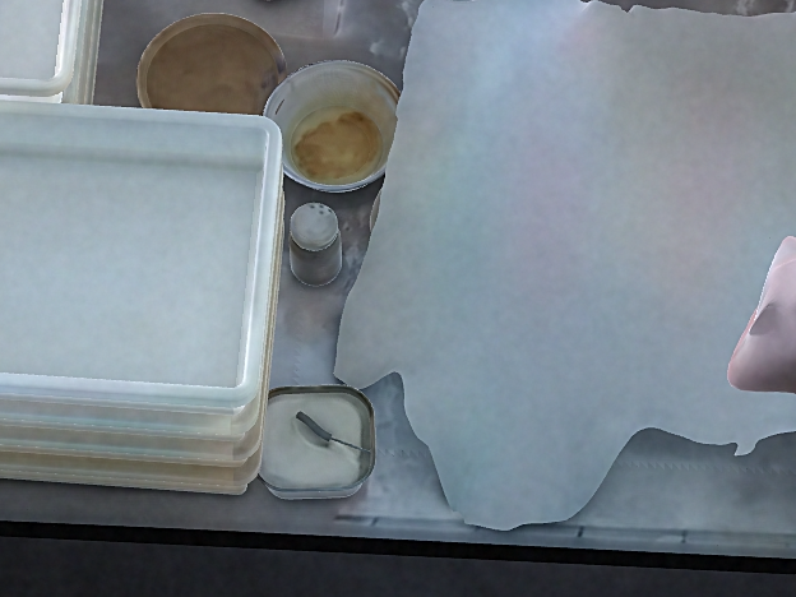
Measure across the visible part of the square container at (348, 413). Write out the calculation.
Physical span ≈ 11.1 cm
Edge pixels: (316, 385), (316, 498)
Apparent span = 498 - 385 = 113 px
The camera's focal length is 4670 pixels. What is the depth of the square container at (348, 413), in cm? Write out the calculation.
Depth = focal length * physical span / apparent span = 4670 * 11.1 / 113 = 458.7 cm
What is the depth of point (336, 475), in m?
4.522
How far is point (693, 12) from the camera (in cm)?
464.4
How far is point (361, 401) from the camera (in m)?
4.555
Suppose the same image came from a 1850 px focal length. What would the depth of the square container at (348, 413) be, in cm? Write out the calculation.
Depth = focal length * physical span / apparent span = 1850 * 11.1 / 113 = 181.7 cm
